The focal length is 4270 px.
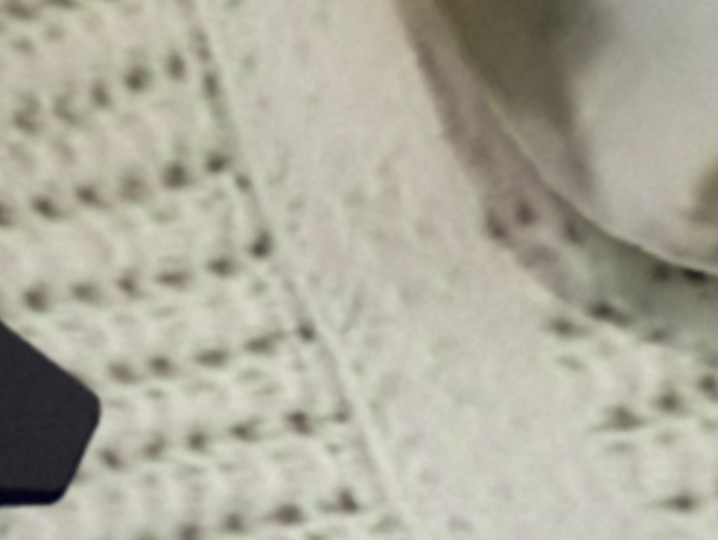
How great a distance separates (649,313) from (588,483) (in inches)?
1.37

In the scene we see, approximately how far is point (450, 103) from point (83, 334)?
0.072m

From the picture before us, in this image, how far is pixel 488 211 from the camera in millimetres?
687

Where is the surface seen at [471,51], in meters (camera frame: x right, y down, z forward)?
(0.018, -0.034, 0.672)

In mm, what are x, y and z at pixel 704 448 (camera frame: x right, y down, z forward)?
(54, 28, 667)

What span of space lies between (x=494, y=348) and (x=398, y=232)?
26 millimetres

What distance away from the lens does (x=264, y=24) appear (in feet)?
2.328

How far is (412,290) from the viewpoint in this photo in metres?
0.681

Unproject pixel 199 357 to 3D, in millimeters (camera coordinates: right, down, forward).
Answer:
(-25, 14, 676)

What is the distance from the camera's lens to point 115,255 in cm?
68.7

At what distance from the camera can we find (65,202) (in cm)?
69.1

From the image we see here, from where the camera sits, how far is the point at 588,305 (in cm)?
68.1

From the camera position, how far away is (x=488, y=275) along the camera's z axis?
0.683 meters

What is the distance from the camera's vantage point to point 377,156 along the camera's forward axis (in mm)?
694

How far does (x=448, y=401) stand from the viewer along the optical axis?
670 millimetres
